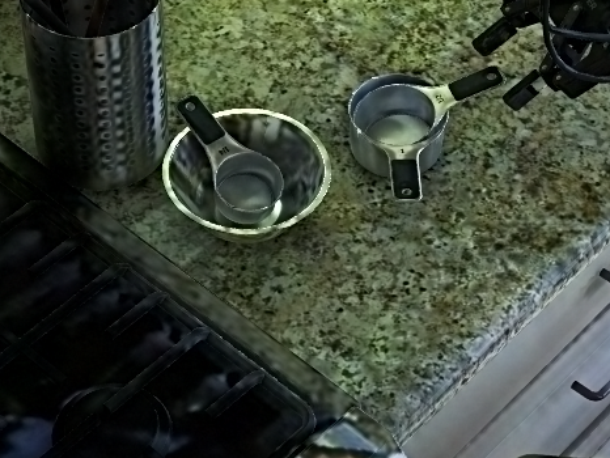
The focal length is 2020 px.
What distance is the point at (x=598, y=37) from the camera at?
approx. 1.57 m
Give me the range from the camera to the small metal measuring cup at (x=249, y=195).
approx. 1.72 m
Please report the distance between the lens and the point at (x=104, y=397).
approx. 1.57 m
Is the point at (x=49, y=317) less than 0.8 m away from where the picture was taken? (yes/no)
no
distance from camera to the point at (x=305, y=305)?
approx. 1.66 m
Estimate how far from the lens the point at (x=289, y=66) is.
approx. 1.83 m
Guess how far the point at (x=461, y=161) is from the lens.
approx. 1.76 m
